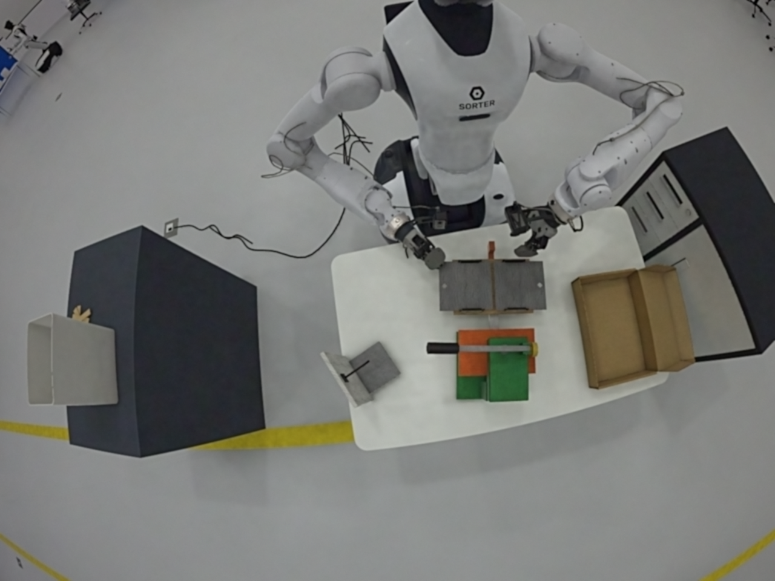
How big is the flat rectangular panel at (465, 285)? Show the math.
True size ~ 14.2 cm
Endpoints: (439, 286), (491, 285)
Size in pixels = sqrt((491 - 439)**2 + (286 - 285)**2) = 52 px
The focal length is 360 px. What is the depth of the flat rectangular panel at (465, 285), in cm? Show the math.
Depth = focal length * true size / size in pixels = 360 * 14.2 / 52 = 98.3 cm
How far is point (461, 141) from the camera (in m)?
0.84
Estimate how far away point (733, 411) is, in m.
1.27
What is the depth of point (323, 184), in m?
0.94
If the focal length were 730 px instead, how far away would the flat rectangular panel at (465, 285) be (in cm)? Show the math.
Depth = focal length * true size / size in pixels = 730 * 14.2 / 52 = 199.3 cm
